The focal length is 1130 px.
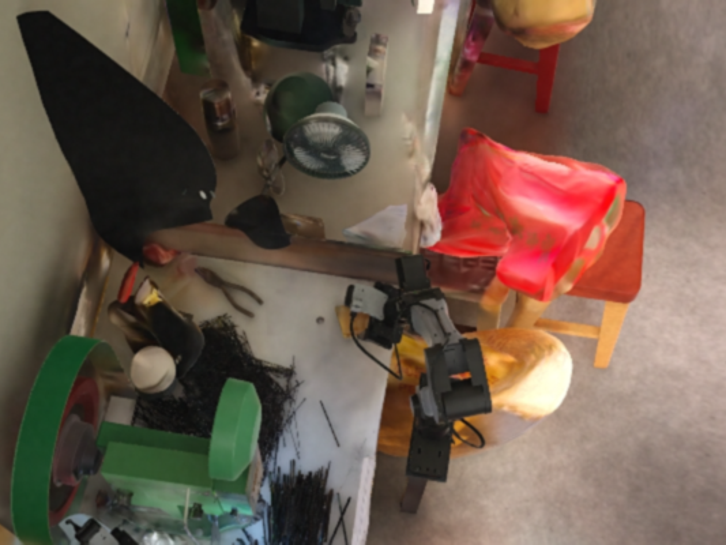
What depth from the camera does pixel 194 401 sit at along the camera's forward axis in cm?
219.3

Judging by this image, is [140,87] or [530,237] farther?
[530,237]

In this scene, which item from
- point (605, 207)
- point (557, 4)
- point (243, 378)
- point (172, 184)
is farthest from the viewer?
point (557, 4)

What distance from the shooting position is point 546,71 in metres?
3.201

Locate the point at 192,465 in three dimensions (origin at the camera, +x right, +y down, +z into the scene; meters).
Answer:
(-0.273, 0.309, 1.818)

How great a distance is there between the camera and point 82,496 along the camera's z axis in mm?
2126

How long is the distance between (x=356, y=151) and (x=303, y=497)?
2.167 feet

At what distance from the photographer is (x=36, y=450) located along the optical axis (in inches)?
66.74

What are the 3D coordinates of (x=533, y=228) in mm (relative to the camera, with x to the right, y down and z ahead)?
(371, -96, 2466)

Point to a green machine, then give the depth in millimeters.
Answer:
(194, 472), 1813 millimeters

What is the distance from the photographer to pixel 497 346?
2598 mm

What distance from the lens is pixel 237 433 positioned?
5.637 ft

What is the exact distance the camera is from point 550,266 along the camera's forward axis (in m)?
2.421

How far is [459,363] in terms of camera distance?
6.114 ft

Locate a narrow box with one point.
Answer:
(377, 96)

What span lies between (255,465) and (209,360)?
40.4 cm

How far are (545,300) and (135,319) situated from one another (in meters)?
0.862

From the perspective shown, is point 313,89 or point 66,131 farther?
point 313,89

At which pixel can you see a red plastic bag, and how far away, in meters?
(519, 220), 2.472 meters

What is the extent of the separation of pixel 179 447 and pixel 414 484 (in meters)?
0.845
